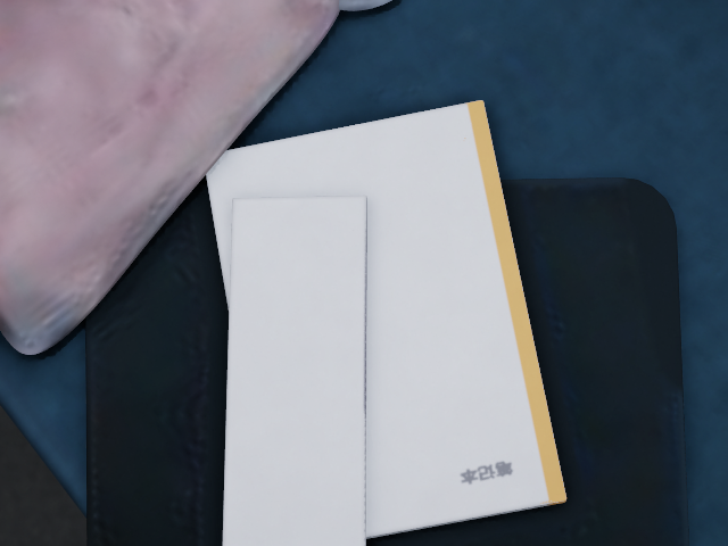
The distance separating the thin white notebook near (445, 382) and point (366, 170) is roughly 11.8cm.
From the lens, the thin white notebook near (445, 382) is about 107.9cm away.
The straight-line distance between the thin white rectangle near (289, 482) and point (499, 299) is 14.0cm.
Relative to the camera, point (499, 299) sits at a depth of 108.7cm.
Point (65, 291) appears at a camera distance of 109.4cm.
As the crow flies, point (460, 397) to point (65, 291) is 20.6cm.
